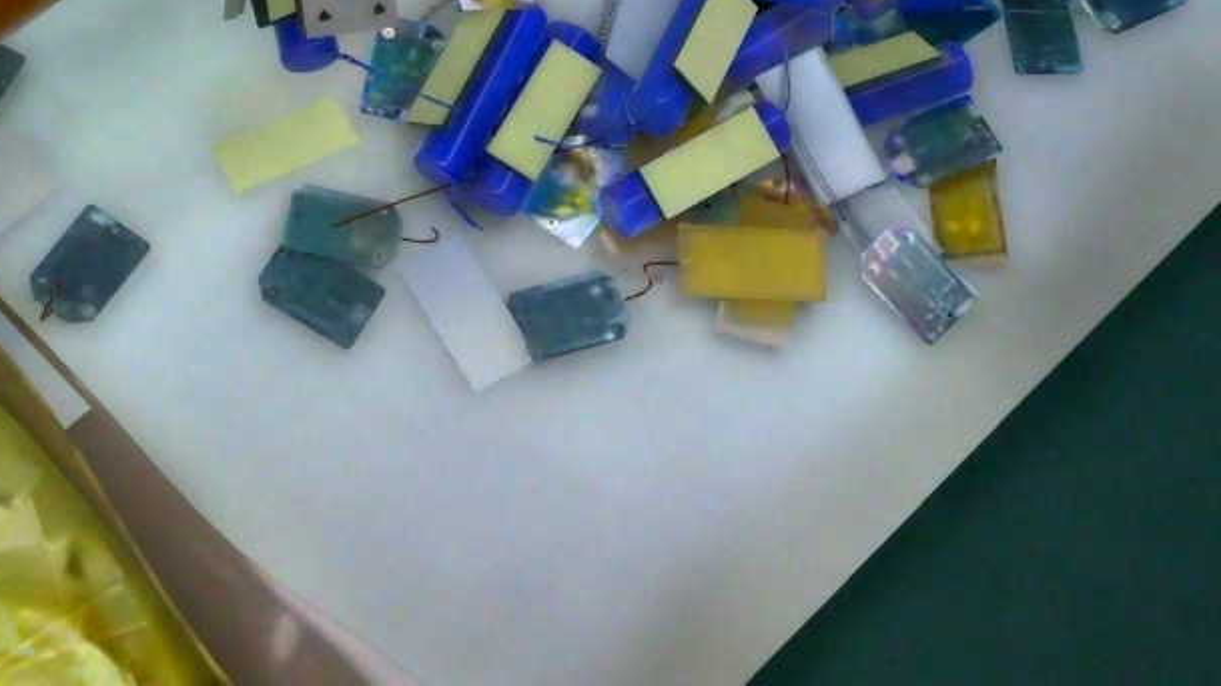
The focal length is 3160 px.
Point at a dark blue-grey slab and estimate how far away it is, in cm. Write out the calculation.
Position in the image: (71, 263)
Edges: (52, 248), (112, 296)
Apparent span = sqrt((112 - 52)^2 + (296 - 248)^2) = 77 px
True span: about 2.4 cm
Distance from the camera = focal length * true span / apparent span = 3160 * 2.4 / 77 = 98.5 cm
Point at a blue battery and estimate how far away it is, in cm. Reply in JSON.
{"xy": [323, 53], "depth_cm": 96.1}
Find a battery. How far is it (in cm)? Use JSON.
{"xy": [875, 97], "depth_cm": 103.7}
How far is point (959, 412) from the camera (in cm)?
101.3
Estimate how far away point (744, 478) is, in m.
0.991
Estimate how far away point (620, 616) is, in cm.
96.5
